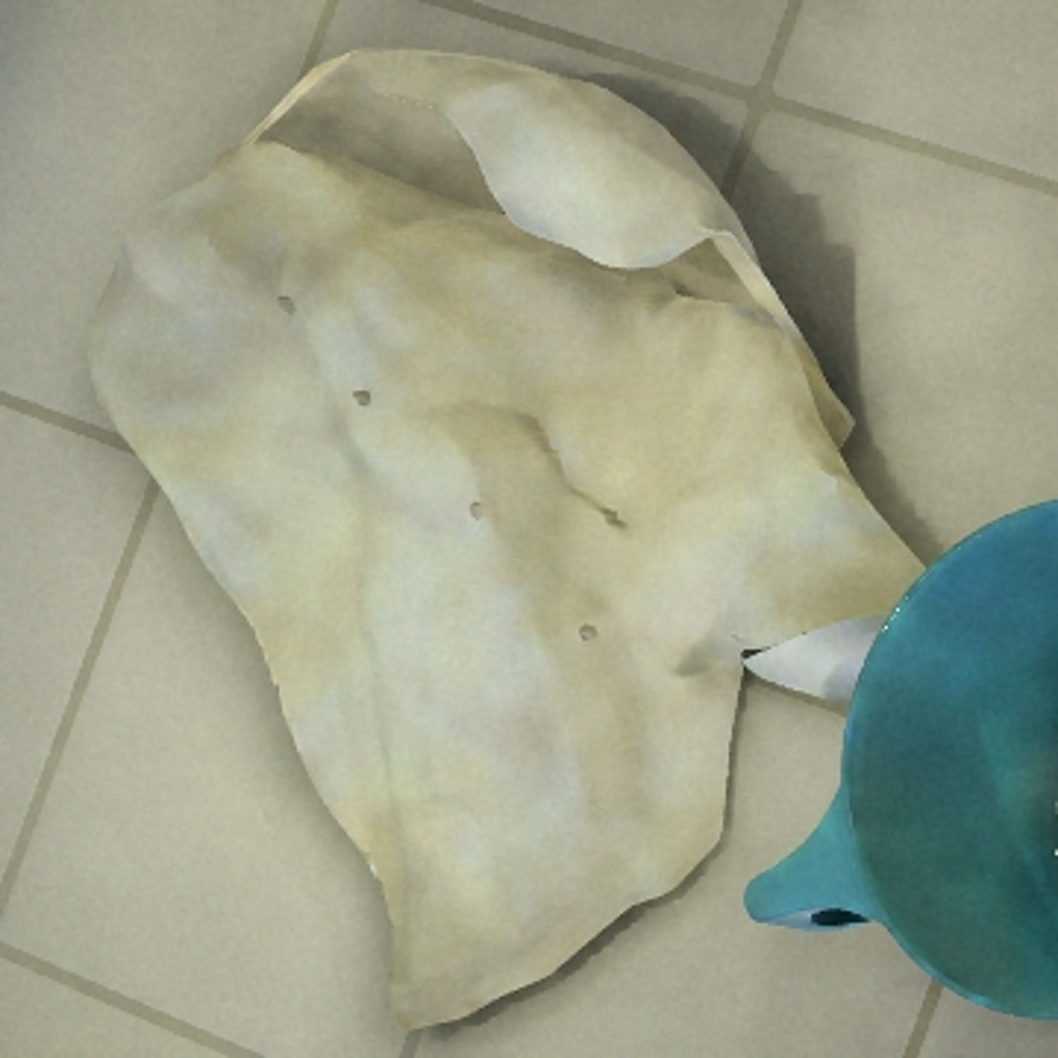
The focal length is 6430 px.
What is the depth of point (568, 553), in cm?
129.9
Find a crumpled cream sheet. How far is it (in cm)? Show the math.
Pixel: (474, 680)
Opposite edges: (311, 70), (694, 866)
Span in the image = sqrt((694 - 311)^2 + (866 - 70)^2) = 883 px
True span: about 18.9 cm
Distance = focal length * true span / span in the image = 6430 * 18.9 / 883 = 137.6 cm
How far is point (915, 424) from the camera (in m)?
1.285
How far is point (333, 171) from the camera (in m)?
1.334
